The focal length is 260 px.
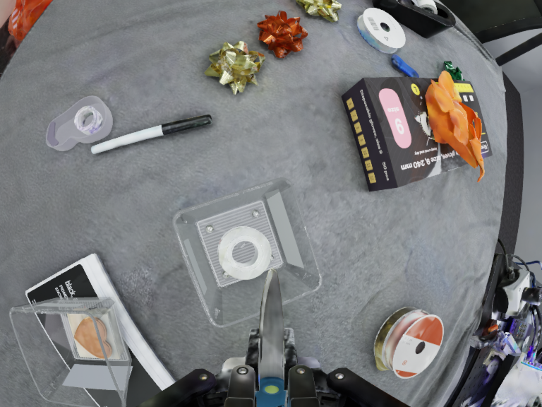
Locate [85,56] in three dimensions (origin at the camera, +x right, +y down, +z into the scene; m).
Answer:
(-0.239, -0.189, 0.238)

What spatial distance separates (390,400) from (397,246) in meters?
0.274

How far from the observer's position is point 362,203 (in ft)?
1.031

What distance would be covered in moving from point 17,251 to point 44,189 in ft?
0.295

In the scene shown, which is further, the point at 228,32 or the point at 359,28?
the point at 359,28

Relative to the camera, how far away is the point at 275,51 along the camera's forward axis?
11.25 inches

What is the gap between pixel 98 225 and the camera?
24.2 centimetres

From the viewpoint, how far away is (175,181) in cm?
26.4

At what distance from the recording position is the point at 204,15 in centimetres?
27.6

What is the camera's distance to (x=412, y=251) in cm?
33.0

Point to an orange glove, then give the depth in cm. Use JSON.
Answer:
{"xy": [444, 98], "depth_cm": 24.9}

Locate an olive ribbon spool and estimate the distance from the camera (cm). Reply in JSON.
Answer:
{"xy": [396, 318], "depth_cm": 30.5}

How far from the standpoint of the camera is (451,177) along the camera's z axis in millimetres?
359

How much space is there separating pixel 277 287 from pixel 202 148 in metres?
0.190

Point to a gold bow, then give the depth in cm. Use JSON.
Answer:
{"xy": [226, 63], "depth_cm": 27.1}

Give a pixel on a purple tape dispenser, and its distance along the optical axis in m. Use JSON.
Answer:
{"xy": [68, 131], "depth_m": 0.233}

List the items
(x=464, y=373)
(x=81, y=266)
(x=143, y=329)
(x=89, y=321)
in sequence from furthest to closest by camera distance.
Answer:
(x=464, y=373) → (x=143, y=329) → (x=81, y=266) → (x=89, y=321)

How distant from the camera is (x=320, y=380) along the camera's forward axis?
4.18 inches

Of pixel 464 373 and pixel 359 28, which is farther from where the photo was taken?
pixel 464 373

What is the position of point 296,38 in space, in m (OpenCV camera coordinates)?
(0.033, -0.216, 0.295)

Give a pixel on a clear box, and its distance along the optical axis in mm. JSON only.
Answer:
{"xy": [53, 352], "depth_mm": 174}

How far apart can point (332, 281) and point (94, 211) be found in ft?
0.936
